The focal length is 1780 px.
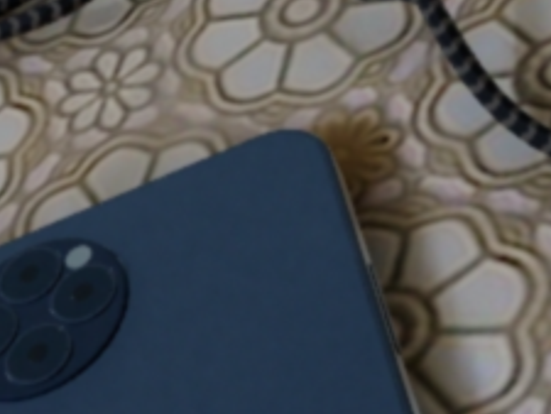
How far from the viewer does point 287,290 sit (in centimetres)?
26.6

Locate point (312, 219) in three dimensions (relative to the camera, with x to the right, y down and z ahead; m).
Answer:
(0.006, 0.002, 0.274)

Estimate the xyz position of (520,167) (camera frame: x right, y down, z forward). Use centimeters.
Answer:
(3.7, -0.6, 27.6)

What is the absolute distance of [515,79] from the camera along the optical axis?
0.290 meters

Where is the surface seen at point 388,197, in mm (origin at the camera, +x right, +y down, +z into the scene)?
(18, -2, 283)

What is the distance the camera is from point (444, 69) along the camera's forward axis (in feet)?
0.976

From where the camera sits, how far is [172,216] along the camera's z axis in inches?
11.24

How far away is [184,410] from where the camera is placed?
10.16 inches

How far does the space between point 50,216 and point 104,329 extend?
0.042 meters

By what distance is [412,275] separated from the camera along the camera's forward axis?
26.9 centimetres

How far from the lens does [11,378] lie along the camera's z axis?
0.896 ft

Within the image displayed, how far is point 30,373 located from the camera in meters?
0.272

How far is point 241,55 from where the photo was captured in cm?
32.0
